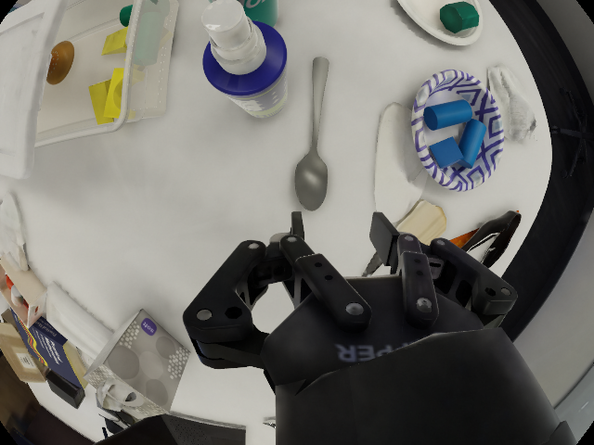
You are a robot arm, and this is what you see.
Depth reading at the crumpled white tissue at (522, 120)? Reply in plain English.
Answer:
From the viewpoint of this photo, the crumpled white tissue at (522, 120) is 23.0 cm away.
what is distance of the spray bottle at (269, 83) to the camera
Reply in plain English.
Answer:
Relative to the camera, the spray bottle at (269, 83) sits at a depth of 12.3 cm.
Judge whether the silver spoon at (314, 187) lies more than 13 cm away from the camera.
Answer:
Yes.
Where along the depth axis is the grey patterned tissue box at (127, 366), counting from the camera? Reply in plain English.
Answer:
The distance from the camera to the grey patterned tissue box at (127, 366) comes out to 23.7 cm.
Work out whether point (432, 344) or point (119, 199) is the more distant one. Reply in plain English.
Answer:
For point (432, 344) versus point (119, 199), the deeper object is point (119, 199).
By how much does the camera's distance to point (340, 162) exceed its distance to point (354, 391)? Reply in plain English.
Answer:
With point (354, 391) set to zero depth, point (340, 162) sits at 23.8 cm.
Checking: how far is the spray bottle at (269, 83) from the silver spoon at (314, 187)? Reply in plain English.
Answer:
Measured in 3D, the distance from the spray bottle at (269, 83) to the silver spoon at (314, 187) is 16.0 cm.
How far off is point (368, 273) from whoever took this picture? Reply in plain English.
Answer:
Point (368, 273) is at a depth of 31.9 cm.
